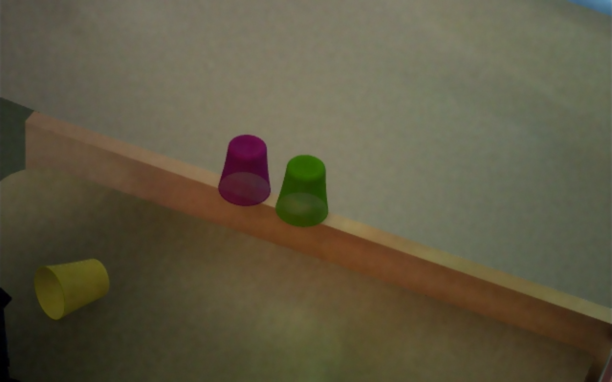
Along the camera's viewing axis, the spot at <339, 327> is 276cm out.
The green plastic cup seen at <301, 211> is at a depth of 281cm.
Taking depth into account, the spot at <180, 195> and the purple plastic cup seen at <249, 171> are 15cm apart.
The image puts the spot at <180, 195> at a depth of 291cm.
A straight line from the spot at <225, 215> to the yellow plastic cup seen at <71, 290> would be 31cm long.
